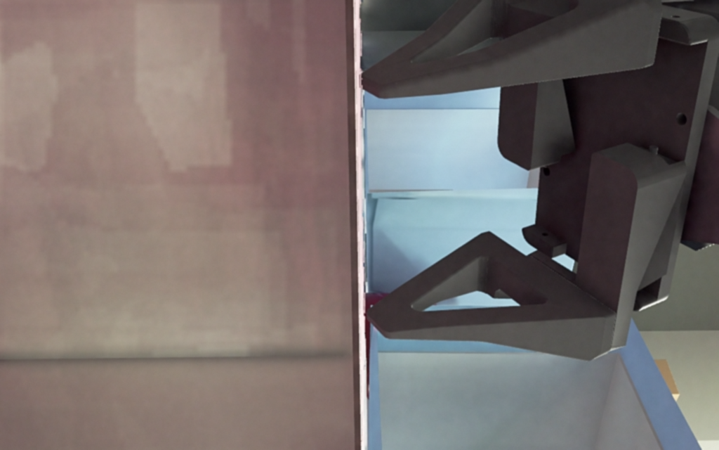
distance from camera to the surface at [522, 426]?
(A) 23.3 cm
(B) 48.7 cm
(B) 48.7 cm
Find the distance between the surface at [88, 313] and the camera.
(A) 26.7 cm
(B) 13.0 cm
(A) 26.7 cm
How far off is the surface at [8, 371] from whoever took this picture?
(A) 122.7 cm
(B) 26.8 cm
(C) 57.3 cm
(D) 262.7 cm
(B) 26.8 cm
